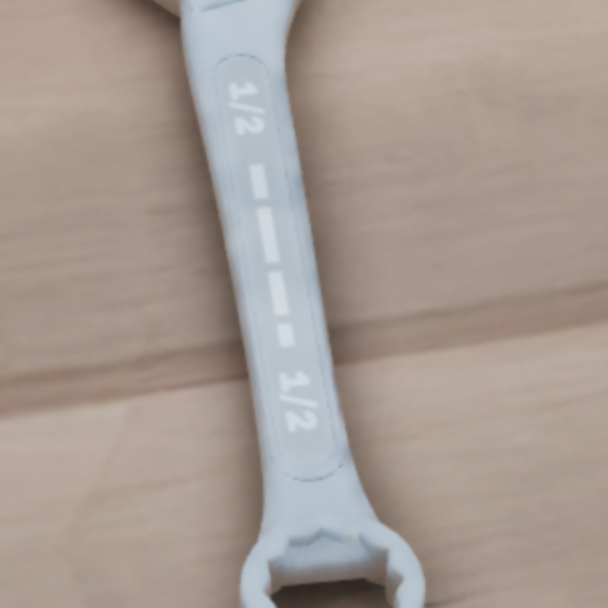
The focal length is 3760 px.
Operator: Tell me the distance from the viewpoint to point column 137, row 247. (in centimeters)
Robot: 43.9
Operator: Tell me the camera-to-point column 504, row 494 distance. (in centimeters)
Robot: 41.8
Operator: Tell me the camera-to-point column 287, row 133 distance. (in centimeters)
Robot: 44.3
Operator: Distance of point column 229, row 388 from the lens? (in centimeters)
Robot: 42.6
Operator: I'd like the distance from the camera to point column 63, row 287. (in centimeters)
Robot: 43.5
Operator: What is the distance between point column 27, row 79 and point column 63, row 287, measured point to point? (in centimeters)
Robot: 3.3
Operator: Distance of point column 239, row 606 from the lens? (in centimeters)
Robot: 40.2
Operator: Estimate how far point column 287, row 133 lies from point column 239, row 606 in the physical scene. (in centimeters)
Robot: 6.7
